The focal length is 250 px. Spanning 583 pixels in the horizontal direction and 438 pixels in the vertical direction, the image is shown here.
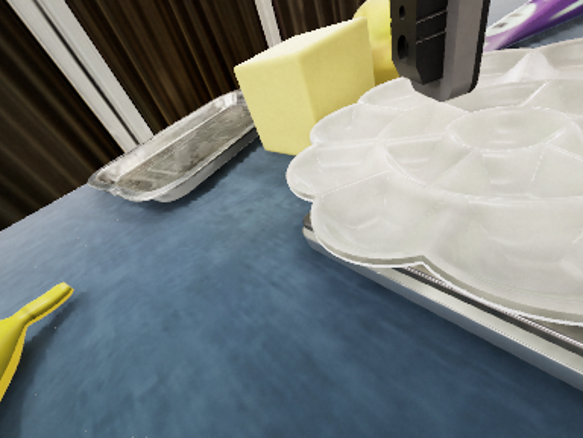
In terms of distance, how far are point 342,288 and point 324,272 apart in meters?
0.011

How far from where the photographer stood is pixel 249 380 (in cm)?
8.6

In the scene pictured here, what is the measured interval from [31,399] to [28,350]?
1.39 inches

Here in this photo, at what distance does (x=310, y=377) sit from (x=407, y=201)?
68mm

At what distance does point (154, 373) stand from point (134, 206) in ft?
0.564

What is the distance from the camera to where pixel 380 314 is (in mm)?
91

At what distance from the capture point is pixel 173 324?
0.113m

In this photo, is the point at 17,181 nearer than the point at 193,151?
No

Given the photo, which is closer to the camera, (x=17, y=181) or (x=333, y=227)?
(x=333, y=227)

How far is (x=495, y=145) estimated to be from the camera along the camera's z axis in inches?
4.35

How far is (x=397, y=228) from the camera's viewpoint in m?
0.092

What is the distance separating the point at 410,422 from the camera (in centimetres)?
6.8

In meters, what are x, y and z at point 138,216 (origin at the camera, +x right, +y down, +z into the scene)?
(-0.128, -0.002, 0.206)

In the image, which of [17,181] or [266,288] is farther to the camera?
[17,181]

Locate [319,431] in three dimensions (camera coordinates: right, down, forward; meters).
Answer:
(0.008, 0.059, 0.071)

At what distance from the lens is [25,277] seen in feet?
0.609

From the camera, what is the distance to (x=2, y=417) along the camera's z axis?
3.99 inches
